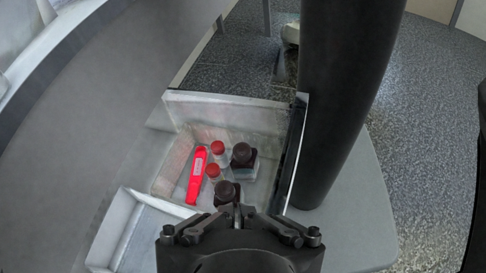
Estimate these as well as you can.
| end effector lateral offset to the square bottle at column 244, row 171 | 1.8 cm right |
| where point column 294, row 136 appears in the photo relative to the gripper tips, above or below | above |
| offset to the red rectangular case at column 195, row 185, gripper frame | 6.1 cm left, 1.7 cm down, 16.0 cm forward |
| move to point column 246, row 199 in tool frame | 2.2 cm right, 3.6 cm down, 14.6 cm forward |
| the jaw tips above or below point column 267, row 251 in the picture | above |
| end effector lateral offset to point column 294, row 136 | 7.2 cm right |
